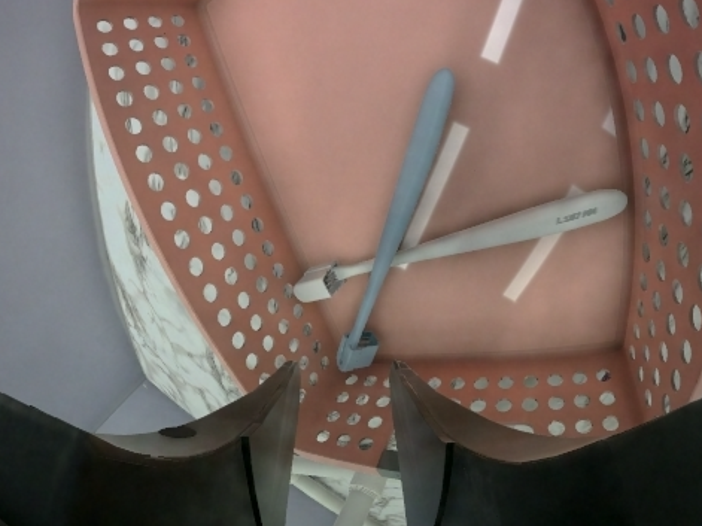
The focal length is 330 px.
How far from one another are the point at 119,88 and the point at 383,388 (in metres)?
0.22

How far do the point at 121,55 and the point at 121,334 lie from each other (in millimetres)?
523

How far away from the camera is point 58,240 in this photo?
0.945 ft

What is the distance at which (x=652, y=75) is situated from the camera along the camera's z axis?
82mm

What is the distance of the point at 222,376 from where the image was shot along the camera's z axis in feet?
1.17

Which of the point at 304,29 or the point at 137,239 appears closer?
the point at 304,29

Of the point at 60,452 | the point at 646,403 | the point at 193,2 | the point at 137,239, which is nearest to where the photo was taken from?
the point at 60,452

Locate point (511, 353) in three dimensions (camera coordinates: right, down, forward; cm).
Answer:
(9.8, 5.5, 17.9)

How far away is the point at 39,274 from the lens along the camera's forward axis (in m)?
0.27

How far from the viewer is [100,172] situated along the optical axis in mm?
272

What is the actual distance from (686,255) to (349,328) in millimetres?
217

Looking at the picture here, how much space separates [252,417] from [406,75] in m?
0.14

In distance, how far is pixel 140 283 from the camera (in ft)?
1.11

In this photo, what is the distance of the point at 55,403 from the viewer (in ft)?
1.15

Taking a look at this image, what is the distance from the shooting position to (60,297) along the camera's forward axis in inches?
12.48

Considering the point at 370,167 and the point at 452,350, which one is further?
the point at 452,350

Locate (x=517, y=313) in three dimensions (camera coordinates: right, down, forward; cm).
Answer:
(9.3, 2.8, 16.5)

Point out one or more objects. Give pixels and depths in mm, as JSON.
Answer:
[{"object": "light blue toothbrush", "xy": [409, 181], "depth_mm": 141}, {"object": "white toothbrush", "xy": [567, 212], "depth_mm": 121}]
